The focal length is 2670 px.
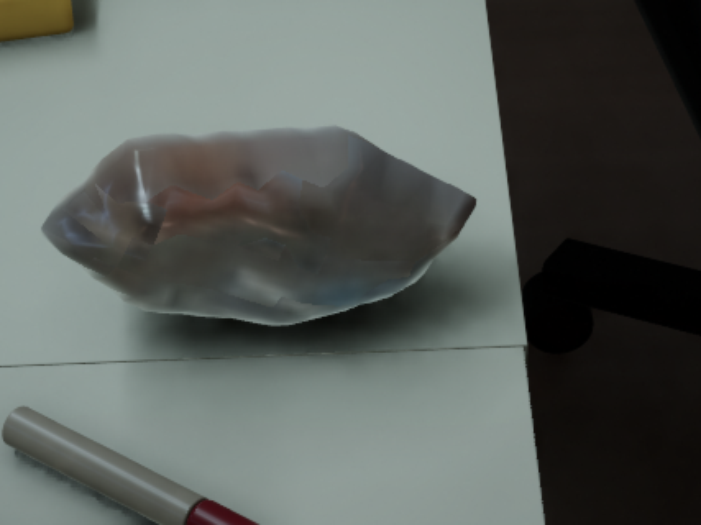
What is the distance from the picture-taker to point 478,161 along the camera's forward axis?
1079 mm

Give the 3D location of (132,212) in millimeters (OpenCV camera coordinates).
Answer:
(-77, -18, 945)

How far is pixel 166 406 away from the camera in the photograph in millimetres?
963

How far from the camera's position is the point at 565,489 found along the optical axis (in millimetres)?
2023

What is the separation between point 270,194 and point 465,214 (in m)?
0.079

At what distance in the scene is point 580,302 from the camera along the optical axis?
2099 mm

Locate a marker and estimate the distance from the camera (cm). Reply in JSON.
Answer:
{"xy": [112, 476], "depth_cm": 91.3}

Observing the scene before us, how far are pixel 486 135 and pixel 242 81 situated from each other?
4.38 inches

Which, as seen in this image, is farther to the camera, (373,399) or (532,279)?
(532,279)

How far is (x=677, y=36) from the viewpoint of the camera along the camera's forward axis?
1.650 meters

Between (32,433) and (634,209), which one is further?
(634,209)

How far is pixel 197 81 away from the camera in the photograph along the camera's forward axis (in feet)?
3.714

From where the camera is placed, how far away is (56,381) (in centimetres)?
97.6

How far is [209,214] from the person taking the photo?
0.945 m

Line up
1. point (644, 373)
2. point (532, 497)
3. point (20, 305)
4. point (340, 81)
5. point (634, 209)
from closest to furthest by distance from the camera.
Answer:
point (532, 497), point (20, 305), point (340, 81), point (644, 373), point (634, 209)

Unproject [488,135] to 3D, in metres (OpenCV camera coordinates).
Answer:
(0.056, -0.052, 1.093)

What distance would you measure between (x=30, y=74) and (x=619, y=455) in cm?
100.1

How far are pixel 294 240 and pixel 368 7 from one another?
0.251 metres
